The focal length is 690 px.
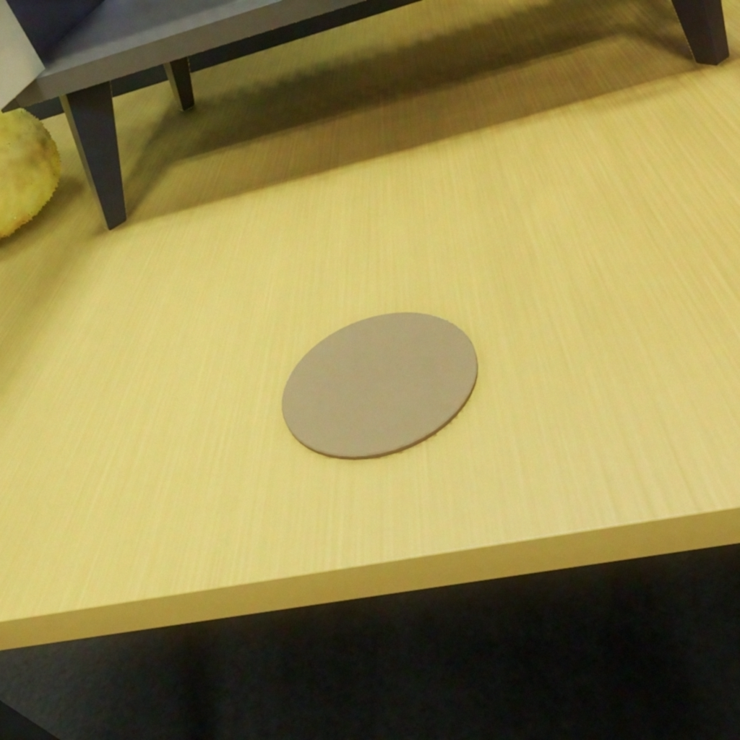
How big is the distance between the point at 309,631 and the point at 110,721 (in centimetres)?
34.0

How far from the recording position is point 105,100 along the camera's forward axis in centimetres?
55.3

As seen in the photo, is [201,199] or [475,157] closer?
[475,157]

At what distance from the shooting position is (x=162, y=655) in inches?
45.03

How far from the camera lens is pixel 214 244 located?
53.3cm

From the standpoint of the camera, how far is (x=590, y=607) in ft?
3.277

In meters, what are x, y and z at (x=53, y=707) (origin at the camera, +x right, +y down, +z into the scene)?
(-0.520, 0.554, 1.132)

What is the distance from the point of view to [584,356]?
1.094 ft

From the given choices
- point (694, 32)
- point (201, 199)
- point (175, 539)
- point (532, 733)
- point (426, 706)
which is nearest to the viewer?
point (175, 539)

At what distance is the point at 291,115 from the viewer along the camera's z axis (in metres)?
0.694

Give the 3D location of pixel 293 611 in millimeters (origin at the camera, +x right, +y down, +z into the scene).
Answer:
(-126, 397, 1135)

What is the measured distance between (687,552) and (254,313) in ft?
2.777

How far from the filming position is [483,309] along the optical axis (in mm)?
382

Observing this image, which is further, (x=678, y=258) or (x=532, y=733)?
(x=532, y=733)

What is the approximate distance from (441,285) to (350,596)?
19.2 centimetres

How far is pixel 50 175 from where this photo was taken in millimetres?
648

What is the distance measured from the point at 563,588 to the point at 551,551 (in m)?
0.827
